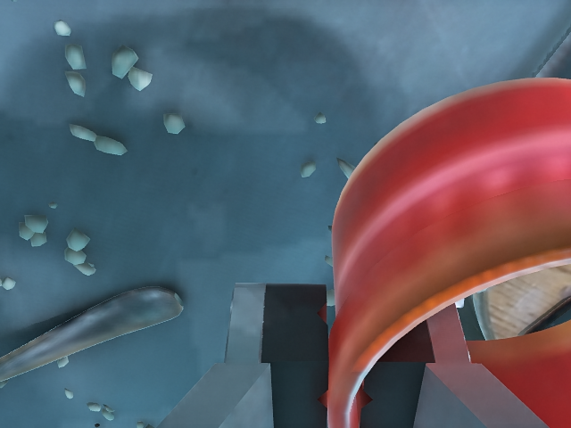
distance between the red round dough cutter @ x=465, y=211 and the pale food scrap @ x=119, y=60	0.12 m
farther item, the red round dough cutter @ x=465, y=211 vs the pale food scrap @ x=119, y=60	the pale food scrap
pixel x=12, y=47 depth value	0.17 m
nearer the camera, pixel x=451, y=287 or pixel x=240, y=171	pixel x=451, y=287
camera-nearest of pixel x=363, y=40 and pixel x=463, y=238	pixel x=463, y=238
